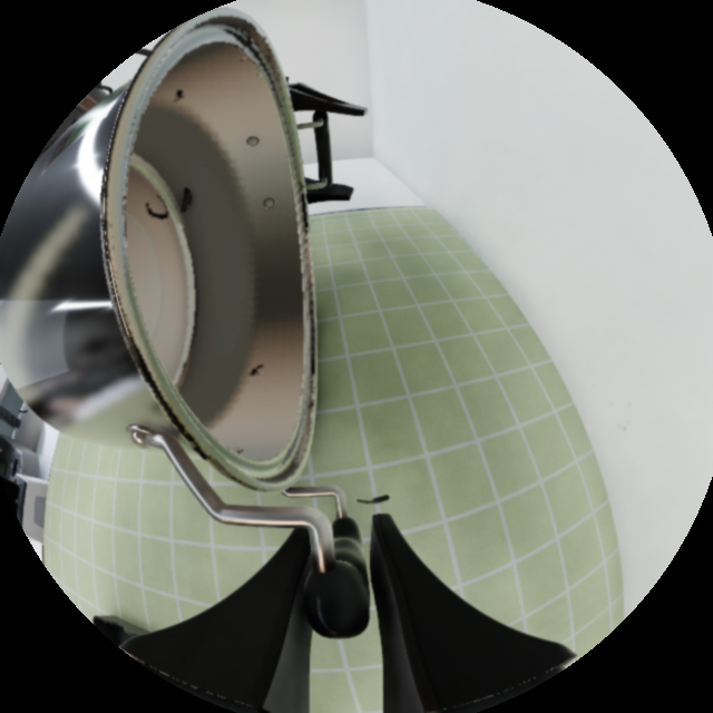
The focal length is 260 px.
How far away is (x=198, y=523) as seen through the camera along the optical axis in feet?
0.442

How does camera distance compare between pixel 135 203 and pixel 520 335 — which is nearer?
pixel 135 203

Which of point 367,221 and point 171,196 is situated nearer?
point 171,196

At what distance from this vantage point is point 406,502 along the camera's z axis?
0.144 metres

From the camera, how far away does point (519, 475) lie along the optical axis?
0.145 meters

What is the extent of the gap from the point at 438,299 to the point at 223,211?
0.226 m

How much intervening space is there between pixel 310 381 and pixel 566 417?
0.218 meters

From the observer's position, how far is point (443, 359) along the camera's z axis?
0.686ft

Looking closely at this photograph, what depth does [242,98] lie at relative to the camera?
8.7 centimetres

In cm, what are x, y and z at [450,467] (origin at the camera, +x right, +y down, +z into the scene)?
(6.3, 7.5, 15.6)

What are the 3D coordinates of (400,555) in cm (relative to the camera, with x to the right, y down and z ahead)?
(1.1, 4.8, 4.9)

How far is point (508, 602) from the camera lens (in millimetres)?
91

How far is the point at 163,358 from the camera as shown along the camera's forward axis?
0.171 meters

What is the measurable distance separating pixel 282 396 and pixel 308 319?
7.8 centimetres

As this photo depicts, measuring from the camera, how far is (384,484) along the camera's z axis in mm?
153

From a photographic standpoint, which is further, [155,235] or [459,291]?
[459,291]

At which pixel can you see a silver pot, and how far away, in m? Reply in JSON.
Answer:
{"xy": [197, 360], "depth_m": 0.204}

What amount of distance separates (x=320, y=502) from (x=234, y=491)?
6.3 centimetres
